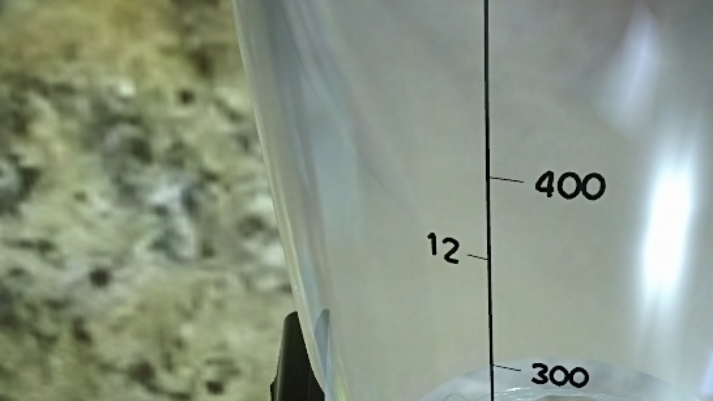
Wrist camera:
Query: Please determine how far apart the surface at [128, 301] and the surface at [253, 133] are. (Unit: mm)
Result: Best guess: 51 millimeters.
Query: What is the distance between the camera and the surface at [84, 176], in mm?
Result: Roughly 193 millimeters from the viewpoint.
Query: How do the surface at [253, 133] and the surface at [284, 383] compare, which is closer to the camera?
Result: The surface at [284, 383] is closest.
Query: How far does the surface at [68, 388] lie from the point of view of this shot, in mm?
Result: I'd estimate 224 millimeters.
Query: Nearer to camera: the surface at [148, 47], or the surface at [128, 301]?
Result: Looks like the surface at [148, 47].
